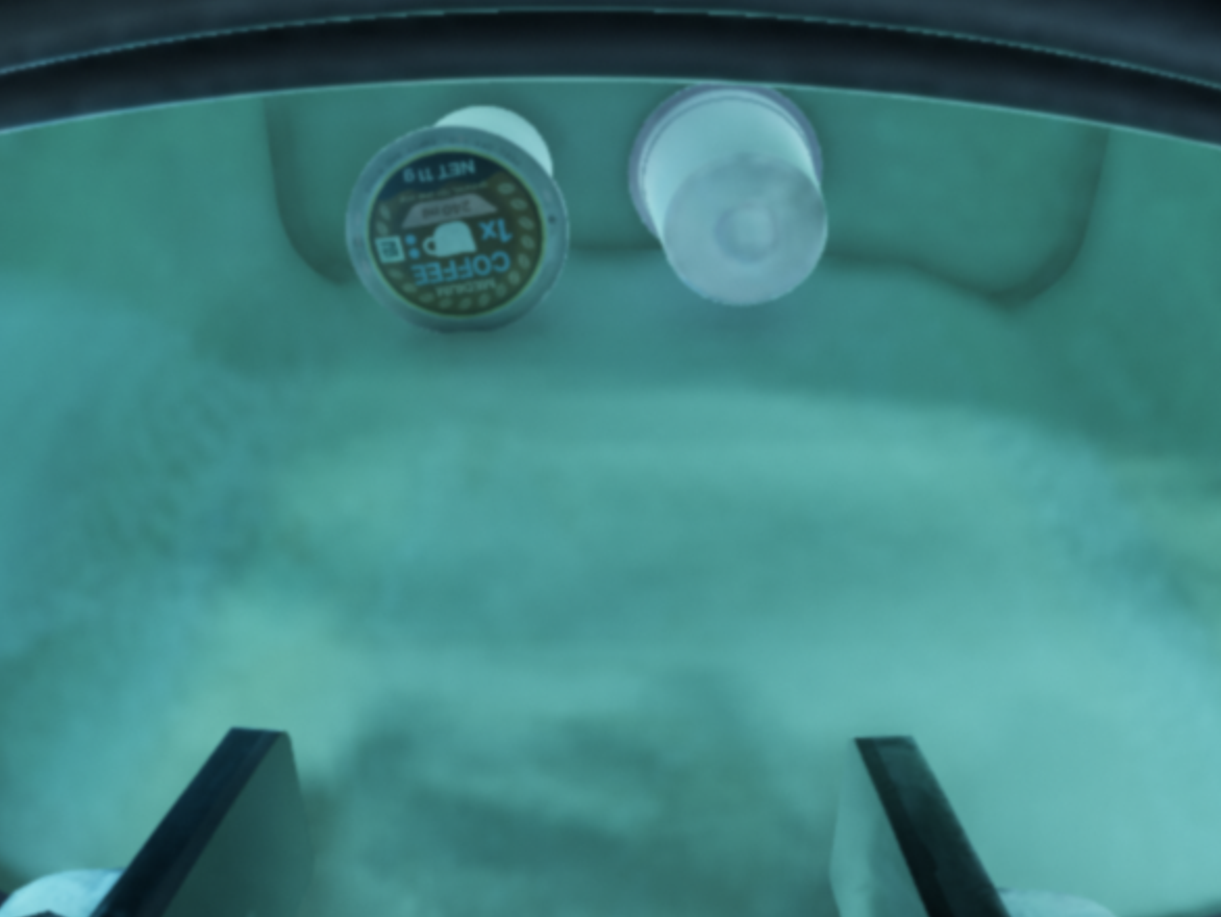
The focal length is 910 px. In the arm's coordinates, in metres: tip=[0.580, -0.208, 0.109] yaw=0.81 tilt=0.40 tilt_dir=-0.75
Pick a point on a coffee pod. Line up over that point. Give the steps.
Coffee pod: at (488, 255)
Going straight down, the gripper lands at: (597, 225)
Offset right in the picture: about -0.023 m
Offset up in the picture: about 0.013 m (measured parallel to the ground, though from here the point appears below the landing spot)
Picture right, in the arm's axes = (cos(yaw), sin(yaw)) = (cos(0.81), sin(0.81)) = (0.689, 0.724)
Picture up, in the arm's axes = (-sin(yaw), cos(yaw)) = (-0.724, 0.689)
Move = offset right * picture right + offset up * picture up = -0.023 * (0.689, 0.724) + 0.013 * (-0.724, 0.689) = (-0.025, -0.008) m
Target = tip + move = (0.580, -0.208) + (-0.025, -0.008) = (0.555, -0.216) m
Distance to move = sqrt((-0.025)^2 + (-0.008)^2) = 0.026 m
Lined up already (within 0.02 m)? 0.026 >= 0.02, so no
